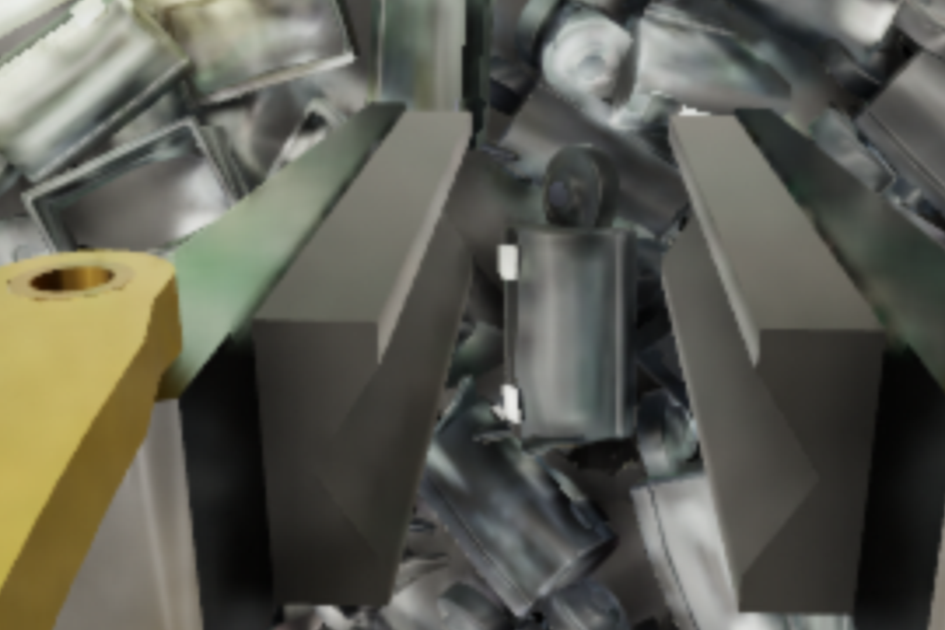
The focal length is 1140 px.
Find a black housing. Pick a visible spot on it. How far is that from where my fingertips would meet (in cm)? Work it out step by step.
Where the fingertips would meet: at (568, 199), depth ≈ 13.3 cm
Black housing: at (586, 355), depth ≈ 14.0 cm
Ahead = object depth − fingertip depth = 14.0 − 13.3 = 0.7 cm
Right of the fingertips ≈ 0.2 cm
Down from the fingertips ≈ 1.9 cm
Total distance = √(ahead² + right² + down²) = √(0.7² + 0.2² + 1.9²) = 2.0 cm
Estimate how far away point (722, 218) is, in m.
0.090
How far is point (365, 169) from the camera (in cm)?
10.4
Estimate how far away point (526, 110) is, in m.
0.151
